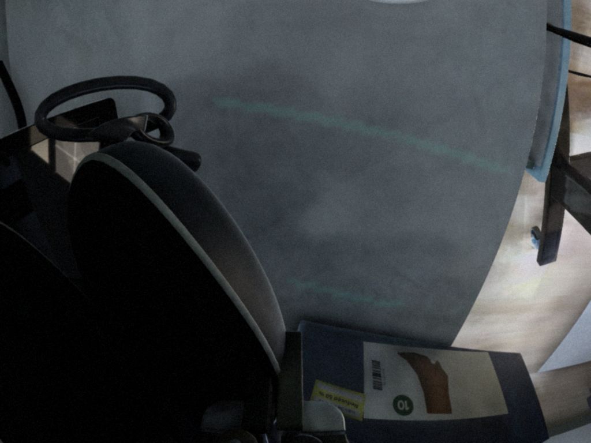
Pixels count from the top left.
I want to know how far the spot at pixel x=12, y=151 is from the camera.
About 8.5 cm.
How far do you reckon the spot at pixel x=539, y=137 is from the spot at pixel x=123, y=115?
Best guess: 54.9 cm.
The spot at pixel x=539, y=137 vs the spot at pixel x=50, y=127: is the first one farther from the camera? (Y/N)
Y.
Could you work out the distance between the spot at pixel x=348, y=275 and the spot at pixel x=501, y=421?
About 20.7 cm, straight-line.
